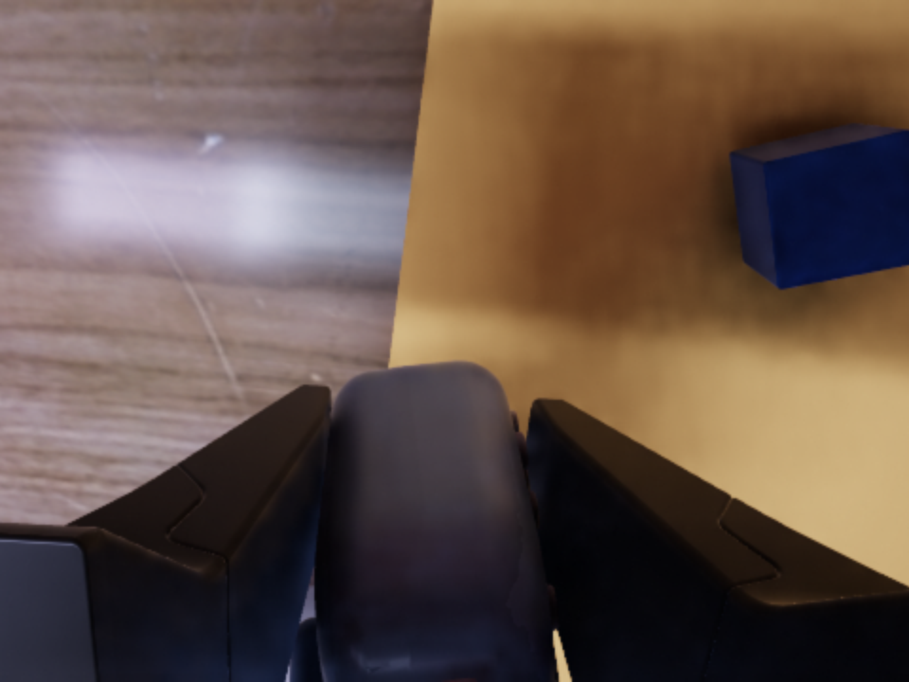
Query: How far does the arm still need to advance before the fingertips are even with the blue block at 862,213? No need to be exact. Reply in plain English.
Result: About 5 centimetres.
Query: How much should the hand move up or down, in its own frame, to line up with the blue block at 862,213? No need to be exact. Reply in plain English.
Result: Roughly 2 centimetres up.
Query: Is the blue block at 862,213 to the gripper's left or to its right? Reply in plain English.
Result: Right, I think.
